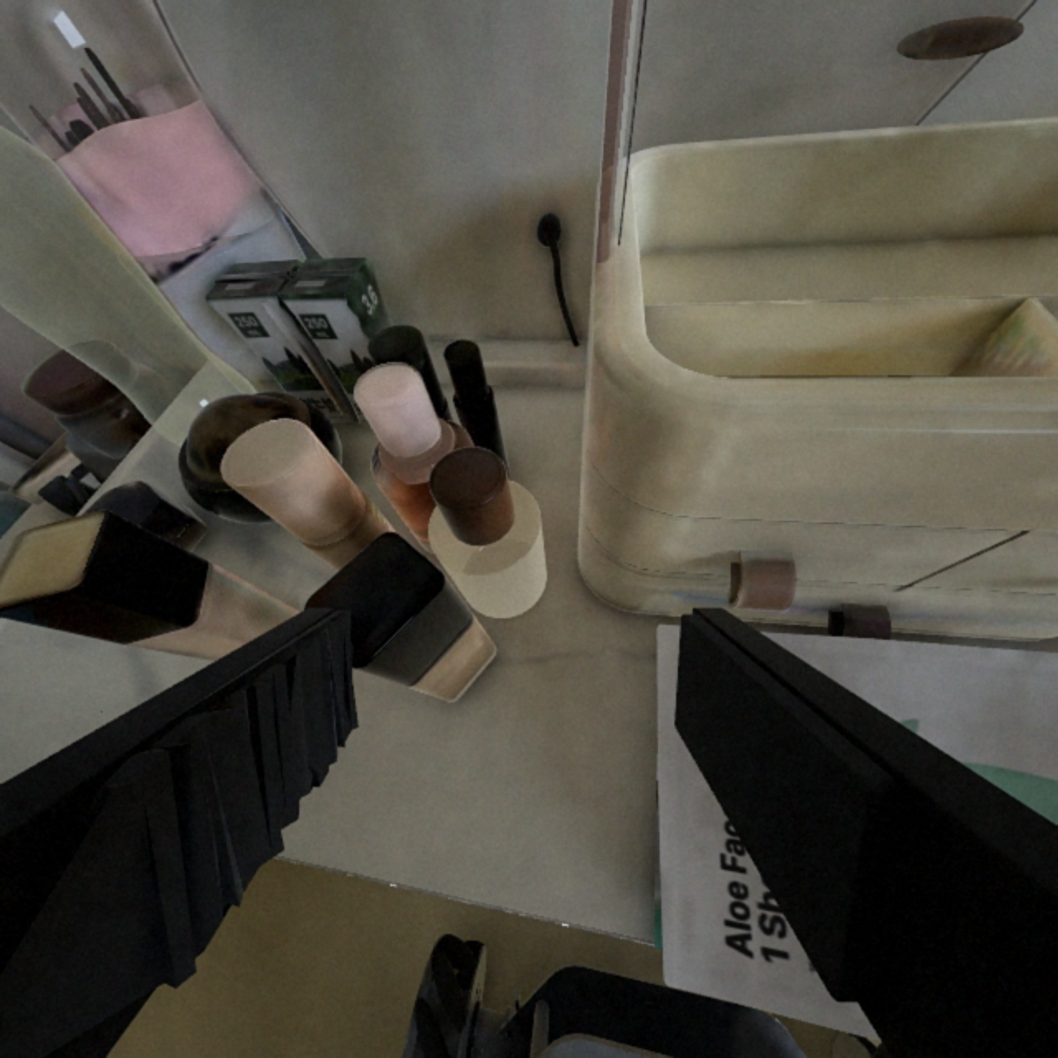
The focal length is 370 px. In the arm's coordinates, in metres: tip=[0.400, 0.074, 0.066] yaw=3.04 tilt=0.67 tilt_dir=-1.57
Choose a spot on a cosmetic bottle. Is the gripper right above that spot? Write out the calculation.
Cosmetic bottle: at (509, 590)
Going straight down, the gripper lands at: (543, 711)
Gap right in the picture ~ -0.014 m
Gap up in the picture ~ 0.051 m
Picture right, in the arm's axes = (cos(yaw), sin(yaw)) = (cos(3.04), sin(3.04)) = (-0.995, 0.101)
Picture up, in the arm's axes = (-sin(yaw), cos(yaw)) = (-0.101, -0.995)
Move = gap right * picture right + gap up * picture up = -0.014 * (-0.995, 0.101) + 0.051 * (-0.101, -0.995) = (0.009, -0.052) m
New position = tip + move = (0.400, 0.074) + (0.009, -0.052) = (0.409, 0.022) m
Length of the move = sqrt(0.009**2 + (-0.052)**2) = 0.053 m
Lined up (within 0.02 m)? 0.053 >= 0.02, so no
